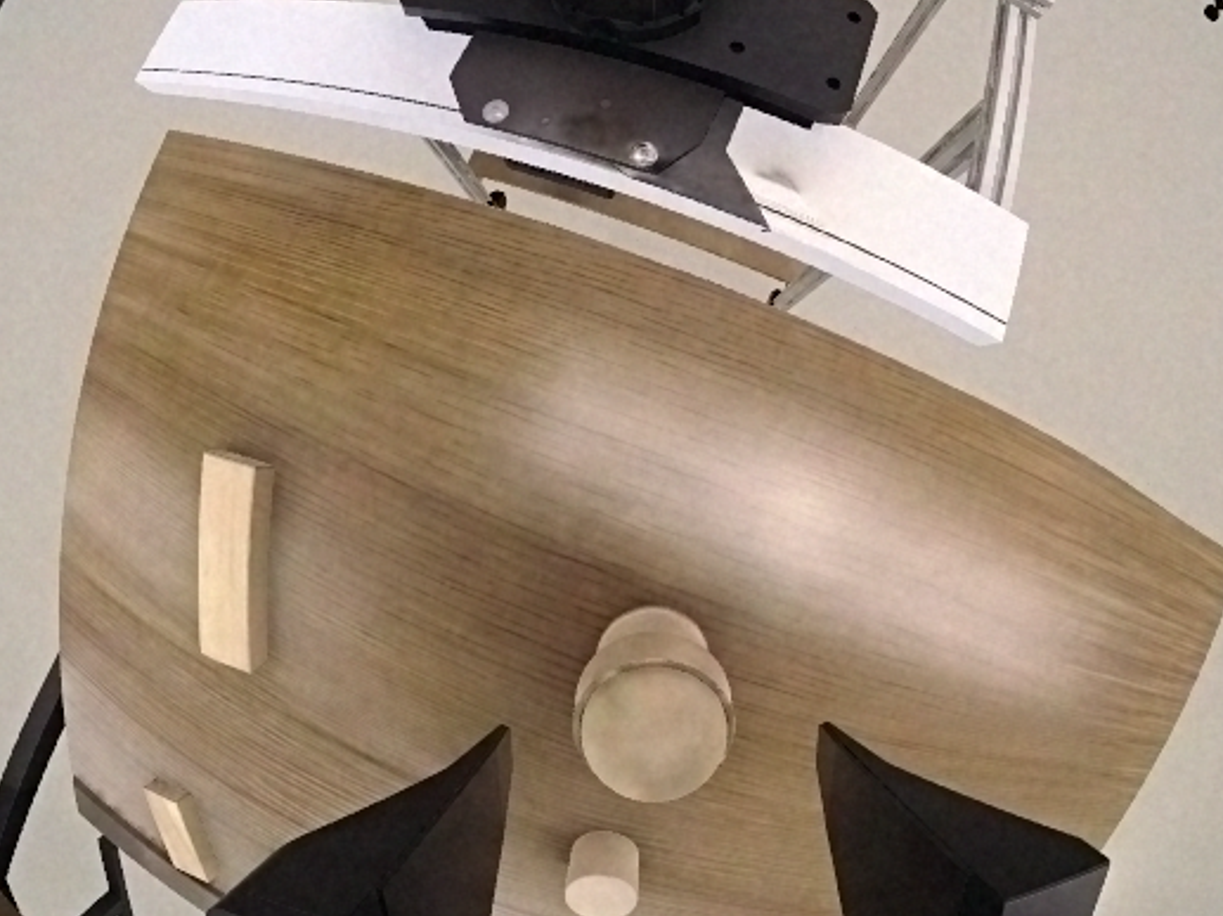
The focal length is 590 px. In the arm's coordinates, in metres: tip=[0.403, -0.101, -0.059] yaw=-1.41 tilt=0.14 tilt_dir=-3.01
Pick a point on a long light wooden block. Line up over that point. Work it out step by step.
Long light wooden block: pixel (242, 543)
Spot straight below the gripper: (664, 736)
Error right in the image ≈ -0.166 m
Error up in the image ≈ 0.031 m
Image right, in the arm's axes = (cos(yaw), sin(yaw)) = (cos(-1.41), sin(-1.41)) = (0.160, -0.987)
Image up, in the arm's axes = (-sin(yaw), cos(yaw)) = (0.987, 0.160)
Move = error right · image right + error up · image up = -0.166 · (0.160, -0.987) + 0.031 · (0.987, 0.160) = (0.004, 0.169) m
Target = tip + move = (0.403, -0.101) + (0.004, 0.169) = (0.407, 0.068) m
Distance to move = √(0.004² + 0.169²) = 0.169 m
Lined up before the move (within 0.02 m)? 0.169 ≥ 0.02, so no
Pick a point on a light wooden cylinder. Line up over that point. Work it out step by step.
Light wooden cylinder: pixel (616, 860)
Spot straight below the gripper: (664, 736)
Error right in the image ≈ -0.017 m
Error up in the image ≈ -0.096 m
Image right, in the arm's axes = (cos(yaw), sin(yaw)) = (cos(-1.41), sin(-1.41)) = (0.160, -0.987)
Image up, in the arm's axes = (-sin(yaw), cos(yaw)) = (0.987, 0.160)
Move = error right · image right + error up · image up = -0.017 · (0.160, -0.987) + (-0.096) · (0.987, 0.160) = (-0.097, 0.001) m
Target = tip + move = (0.403, -0.101) + (-0.097, 0.001) = (0.306, -0.100) m
Distance to move = √((-0.097)² + 0.001²) = 0.097 m
Lined up before the move (within 0.02 m)? 0.097 ≥ 0.02, so no
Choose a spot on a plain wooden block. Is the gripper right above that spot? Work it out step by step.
Plain wooden block: pixel (159, 796)
Spot straight below the gripper: (664, 736)
Error right in the image ≈ -0.271 m
Error up in the image ≈ -0.123 m
Image right, in the arm's axes = (cos(yaw), sin(yaw)) = (cos(-1.41), sin(-1.41)) = (0.160, -0.987)
Image up, in the arm's axes = (-sin(yaw), cos(yaw)) = (0.987, 0.160)
Move = error right · image right + error up · image up = -0.271 · (0.160, -0.987) + (-0.123) · (0.987, 0.160) = (-0.165, 0.248) m
Target = tip + move = (0.403, -0.101) + (-0.165, 0.248) = (0.238, 0.147) m
Distance to move = √((-0.165)² + 0.248²) = 0.298 m
Lined up (within 0.02 m)? 0.298 ≥ 0.02, so no
